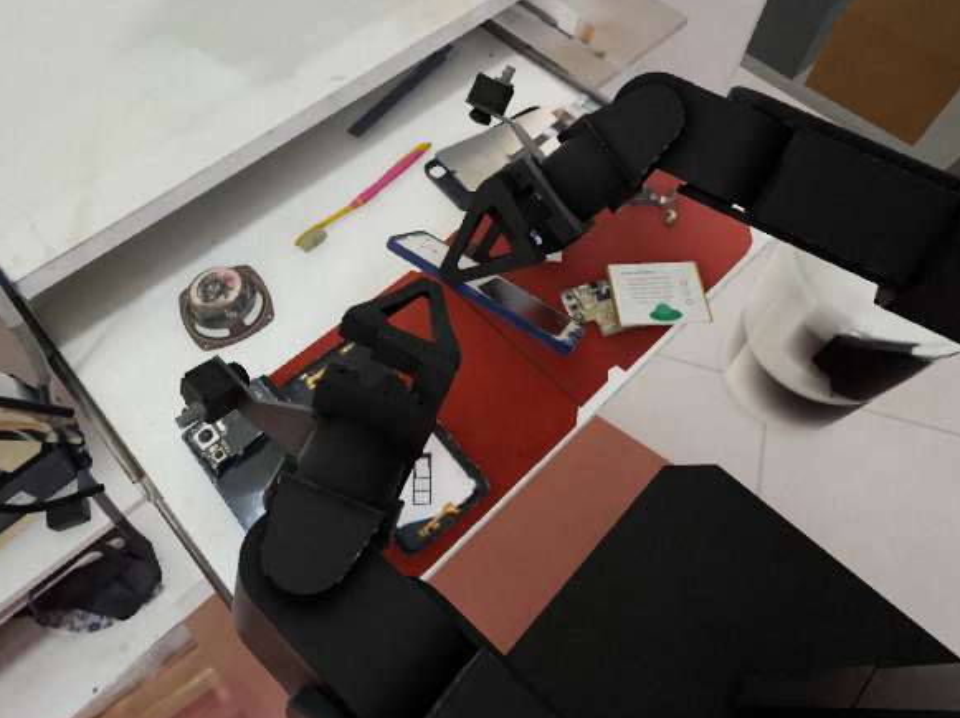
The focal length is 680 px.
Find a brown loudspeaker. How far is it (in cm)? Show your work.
Location: (212, 306)
Edge pixels: (183, 322), (266, 287)
Size in the image = √((266 − 183)² + (322 − 287)²) = 90 px
True size ≈ 7.9 cm
Distance from the camera = focal length × true size ÷ size in the image = 680 × 7.9 ÷ 90 = 59.7 cm
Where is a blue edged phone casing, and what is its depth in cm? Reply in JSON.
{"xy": [562, 330], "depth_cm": 50.9}
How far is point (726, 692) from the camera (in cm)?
94.6
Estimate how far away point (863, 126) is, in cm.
165.8
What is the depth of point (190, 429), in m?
0.541
